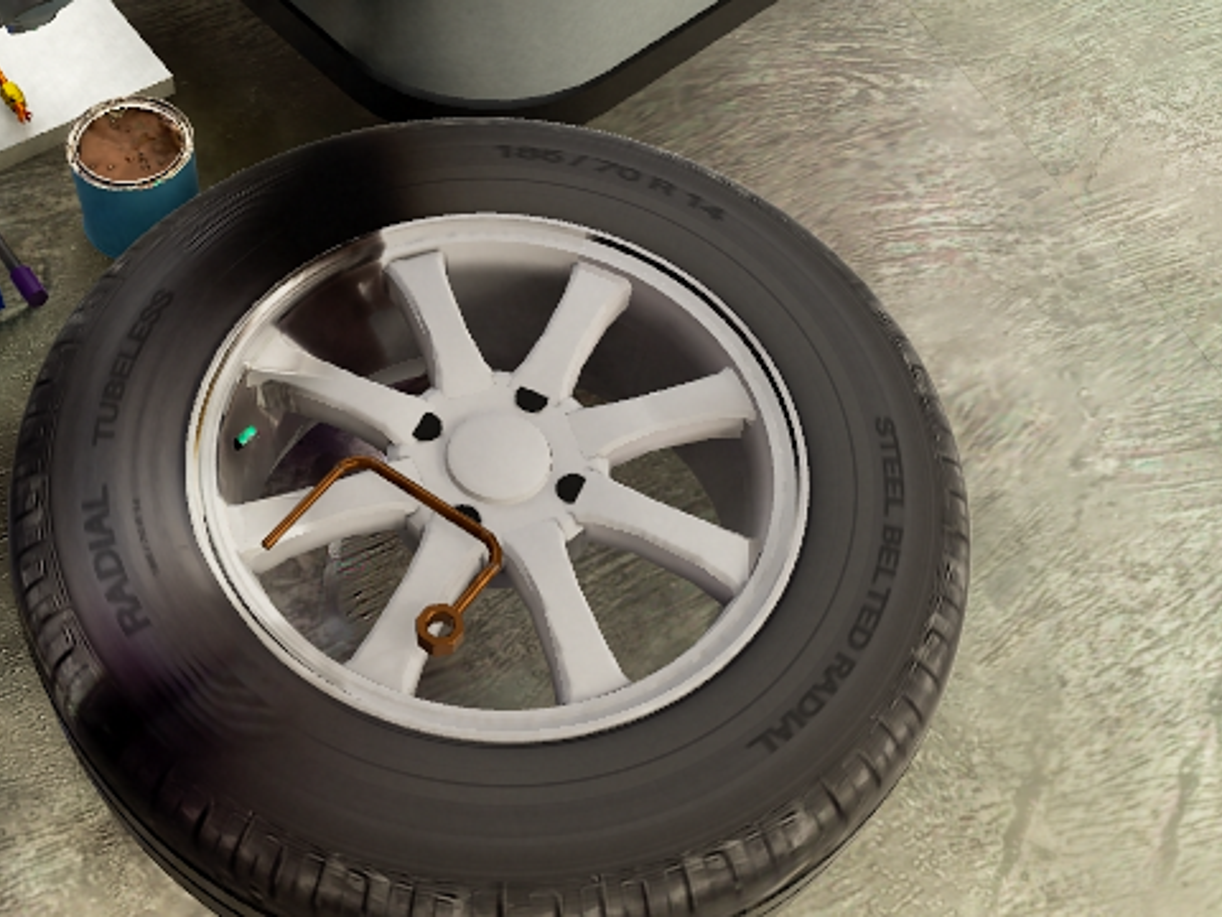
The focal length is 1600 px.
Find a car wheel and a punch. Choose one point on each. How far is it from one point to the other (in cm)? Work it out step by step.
Car wheel: at (841, 627), depth ≈ 94.6 cm
Punch: at (34, 286), depth ≈ 125.8 cm
Gap across the image ≈ 61.2 cm
Depth gap = 125.8 - 94.6 = 31.2 cm
Straight-line distance = √(gap across the image² + depth gap²) = √(61.2² + 31.2²) = 68.7 cm
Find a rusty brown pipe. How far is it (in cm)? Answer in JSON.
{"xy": [454, 612], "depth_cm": 93.6}
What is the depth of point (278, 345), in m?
1.057
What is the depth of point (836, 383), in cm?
104.3
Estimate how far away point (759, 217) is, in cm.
111.8
